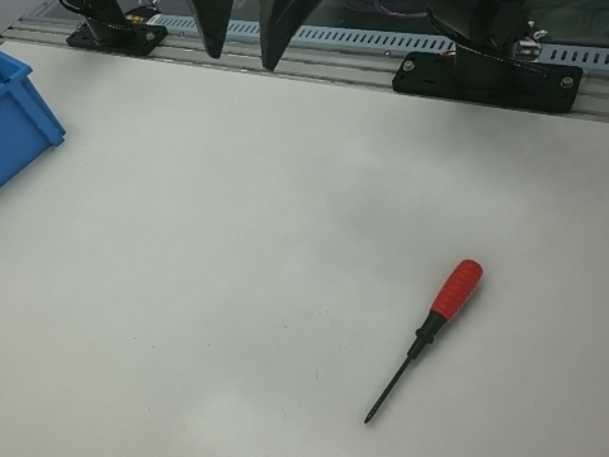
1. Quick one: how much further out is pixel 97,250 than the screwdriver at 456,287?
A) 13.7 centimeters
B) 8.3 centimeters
A
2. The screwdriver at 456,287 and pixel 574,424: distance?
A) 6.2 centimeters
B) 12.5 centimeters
B
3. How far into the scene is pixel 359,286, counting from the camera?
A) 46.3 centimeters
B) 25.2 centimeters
A
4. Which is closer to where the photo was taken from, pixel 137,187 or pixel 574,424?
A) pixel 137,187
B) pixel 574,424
B
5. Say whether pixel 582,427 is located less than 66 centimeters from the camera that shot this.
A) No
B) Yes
B
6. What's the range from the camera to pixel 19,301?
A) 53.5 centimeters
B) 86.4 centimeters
A
